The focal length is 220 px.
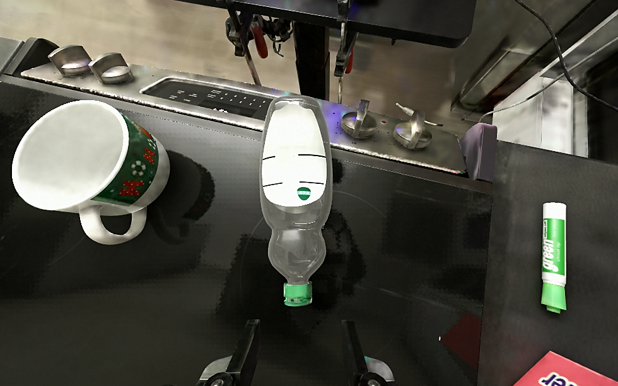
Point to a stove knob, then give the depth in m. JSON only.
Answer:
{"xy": [360, 118], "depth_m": 0.284}

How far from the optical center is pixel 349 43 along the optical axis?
0.39 metres

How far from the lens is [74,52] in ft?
1.22

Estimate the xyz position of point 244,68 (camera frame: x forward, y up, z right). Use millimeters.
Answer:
(1486, 862, -437)

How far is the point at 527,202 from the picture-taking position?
269 millimetres

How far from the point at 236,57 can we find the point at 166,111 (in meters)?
1.47

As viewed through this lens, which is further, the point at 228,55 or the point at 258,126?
the point at 228,55

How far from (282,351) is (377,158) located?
10.26 inches

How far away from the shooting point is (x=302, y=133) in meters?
0.25

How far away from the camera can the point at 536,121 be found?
0.82 meters

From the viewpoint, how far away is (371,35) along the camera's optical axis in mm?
1478

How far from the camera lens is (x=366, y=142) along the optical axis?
0.30 meters

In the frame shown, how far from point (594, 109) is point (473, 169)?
911 mm

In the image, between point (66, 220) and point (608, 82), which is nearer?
point (66, 220)

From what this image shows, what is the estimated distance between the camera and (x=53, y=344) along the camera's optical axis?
264mm

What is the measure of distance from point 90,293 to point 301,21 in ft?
1.67

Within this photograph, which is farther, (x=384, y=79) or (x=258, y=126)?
(x=384, y=79)

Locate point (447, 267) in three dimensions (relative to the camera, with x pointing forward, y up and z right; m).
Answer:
(0.252, -0.088, 0.164)

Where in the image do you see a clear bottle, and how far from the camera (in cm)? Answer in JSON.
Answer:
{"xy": [296, 201], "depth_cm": 22.7}
